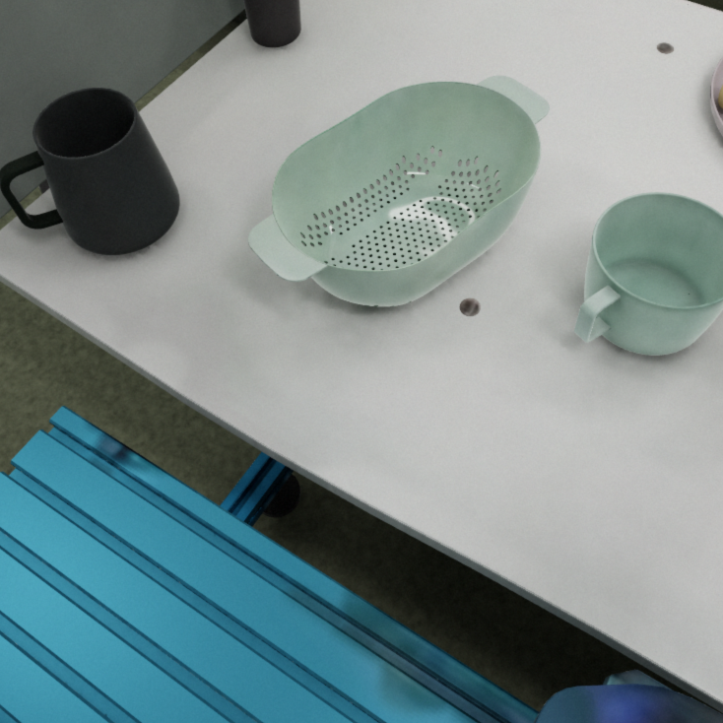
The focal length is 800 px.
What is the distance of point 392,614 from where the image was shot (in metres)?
1.17

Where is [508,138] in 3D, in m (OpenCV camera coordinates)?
(0.142, -0.215, 0.760)

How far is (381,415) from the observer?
0.69m

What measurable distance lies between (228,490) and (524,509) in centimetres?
73.4

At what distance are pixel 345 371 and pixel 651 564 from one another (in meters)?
0.29

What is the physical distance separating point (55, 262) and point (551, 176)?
0.51m

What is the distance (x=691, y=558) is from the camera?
611mm

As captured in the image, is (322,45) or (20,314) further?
(20,314)

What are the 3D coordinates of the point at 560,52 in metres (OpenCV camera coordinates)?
(0.234, -0.363, 0.924)

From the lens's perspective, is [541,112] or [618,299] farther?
[541,112]

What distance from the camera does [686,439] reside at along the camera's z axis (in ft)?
2.17

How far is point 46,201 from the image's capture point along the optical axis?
0.83 metres

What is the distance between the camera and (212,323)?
0.74 meters

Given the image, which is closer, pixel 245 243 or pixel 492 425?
pixel 492 425

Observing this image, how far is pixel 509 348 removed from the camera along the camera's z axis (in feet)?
2.35

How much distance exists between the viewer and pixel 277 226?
0.67 meters

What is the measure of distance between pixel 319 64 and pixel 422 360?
42.6 cm
